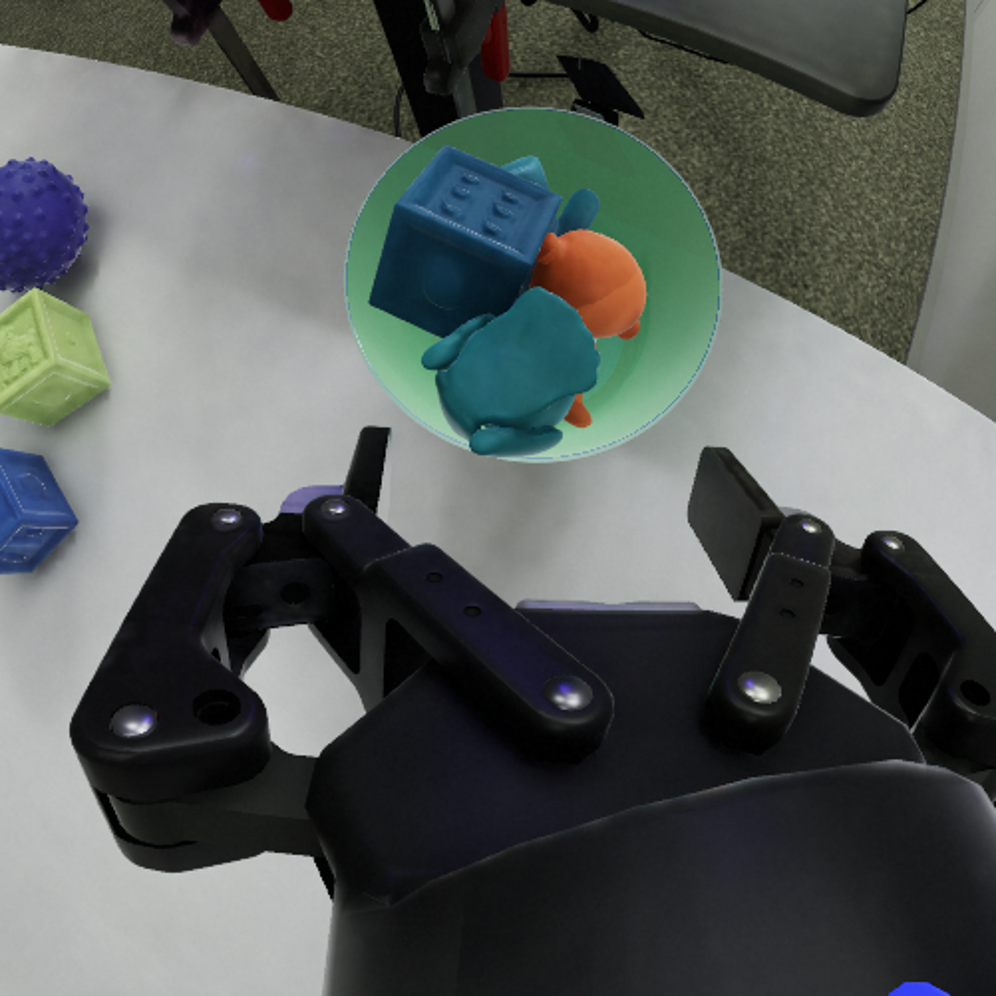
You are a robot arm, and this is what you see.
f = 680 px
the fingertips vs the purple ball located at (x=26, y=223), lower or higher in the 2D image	lower
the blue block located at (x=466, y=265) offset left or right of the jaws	left 0.7 inches
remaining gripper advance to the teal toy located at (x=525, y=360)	2.4 inches
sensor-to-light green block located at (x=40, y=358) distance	13.0 inches
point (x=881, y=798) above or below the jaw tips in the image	below
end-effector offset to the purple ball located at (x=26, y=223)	left 10.2 inches, up 1.9 inches and forward 7.3 inches
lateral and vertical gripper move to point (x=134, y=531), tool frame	left 7.8 inches and down 4.9 inches
